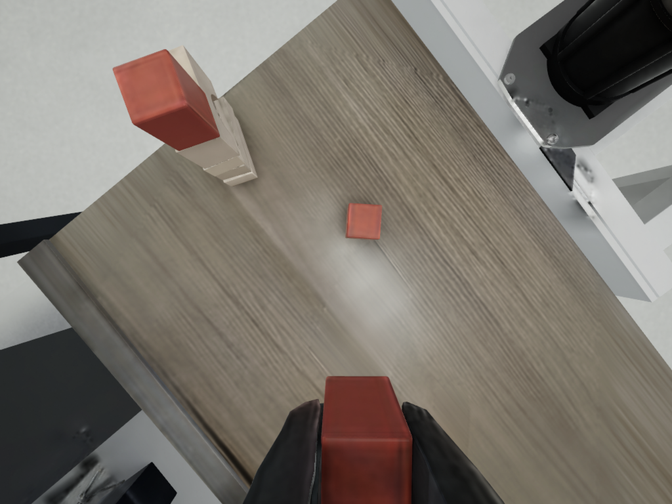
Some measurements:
Give the 3D distance separating the red cube at x=160, y=96 and the pale wooden block at x=243, y=178. Measure in m. Number only. Answer: 0.097
how far between pixel x=327, y=396 and pixel x=598, y=6
Measure in m. Number only. Answer: 0.345
Estimate the true distance between pixel x=640, y=197 and pixel x=631, y=201. Measure in m. Number only. Answer: 0.013
